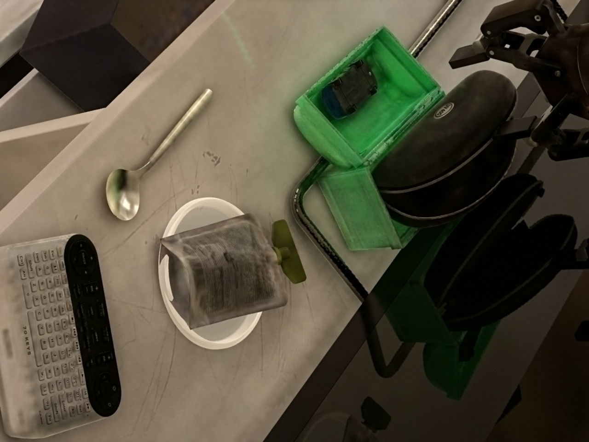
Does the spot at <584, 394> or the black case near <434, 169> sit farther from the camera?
the black case near <434, 169>

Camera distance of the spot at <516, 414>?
1.18 metres

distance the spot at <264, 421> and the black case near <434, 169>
0.25 metres

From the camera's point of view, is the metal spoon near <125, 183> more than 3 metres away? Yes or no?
no

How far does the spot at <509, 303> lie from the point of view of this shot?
1.30 metres

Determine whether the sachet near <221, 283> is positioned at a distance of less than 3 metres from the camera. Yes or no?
yes

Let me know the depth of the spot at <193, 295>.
1.26 metres

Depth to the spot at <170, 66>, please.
1.31 metres

